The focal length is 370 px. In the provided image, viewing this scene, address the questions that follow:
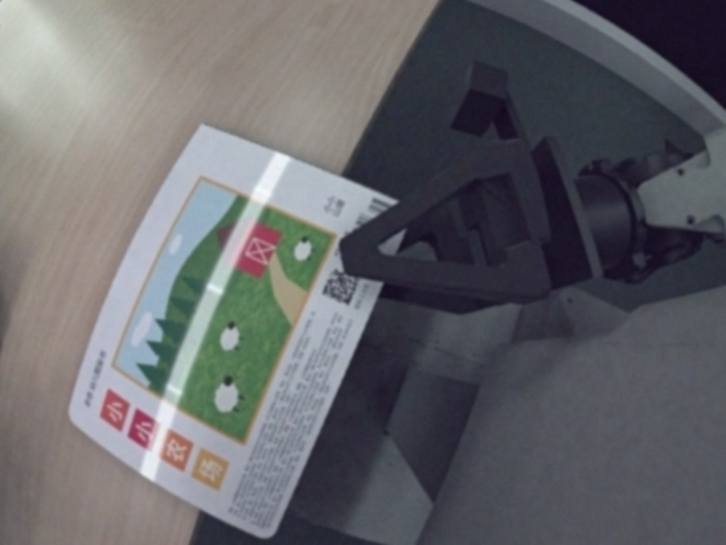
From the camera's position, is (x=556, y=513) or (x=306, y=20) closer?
(x=556, y=513)

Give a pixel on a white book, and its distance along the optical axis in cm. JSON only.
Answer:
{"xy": [245, 380], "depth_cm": 15.4}

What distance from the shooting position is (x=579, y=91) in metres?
1.020

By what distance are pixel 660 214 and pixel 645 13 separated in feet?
4.902

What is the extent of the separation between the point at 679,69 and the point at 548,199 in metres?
1.703

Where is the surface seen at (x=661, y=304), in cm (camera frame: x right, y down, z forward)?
(10.2, 1.2, 9.6)

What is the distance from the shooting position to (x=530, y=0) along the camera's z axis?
96.4 centimetres

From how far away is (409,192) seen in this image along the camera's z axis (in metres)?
0.886

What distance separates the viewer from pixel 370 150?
35.58 inches

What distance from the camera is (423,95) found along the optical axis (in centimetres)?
95.4

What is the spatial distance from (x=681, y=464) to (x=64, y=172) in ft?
1.082

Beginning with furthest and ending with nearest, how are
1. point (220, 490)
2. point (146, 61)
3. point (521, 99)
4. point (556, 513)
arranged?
point (521, 99) > point (146, 61) > point (220, 490) > point (556, 513)

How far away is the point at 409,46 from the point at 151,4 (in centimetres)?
22.5

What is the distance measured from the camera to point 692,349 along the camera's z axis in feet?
0.243

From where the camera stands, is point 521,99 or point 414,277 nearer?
point 414,277

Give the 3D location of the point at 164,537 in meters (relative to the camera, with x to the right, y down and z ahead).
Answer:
(-0.111, 0.145, 0.144)

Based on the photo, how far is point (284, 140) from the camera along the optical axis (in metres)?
0.194

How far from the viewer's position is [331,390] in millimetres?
156
